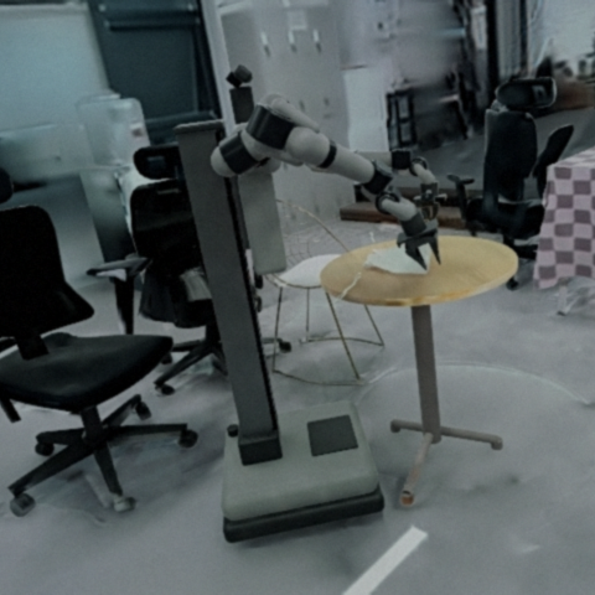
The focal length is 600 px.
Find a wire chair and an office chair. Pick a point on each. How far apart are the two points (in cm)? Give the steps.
Wire chair: pixel (303, 275), depth ~ 269.4 cm
Office chair: pixel (502, 187), depth ~ 341.7 cm
Offset in the image plane ~ 119.5 cm
Depth offset = 341.7 - 269.4 = 72.3 cm
Distance = sqrt(offset in the image plane**2 + depth offset**2) = sqrt(119.5**2 + 72.3**2) = 139.7 cm
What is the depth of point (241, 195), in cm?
161.7
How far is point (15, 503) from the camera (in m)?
2.077
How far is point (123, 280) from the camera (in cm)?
229.0
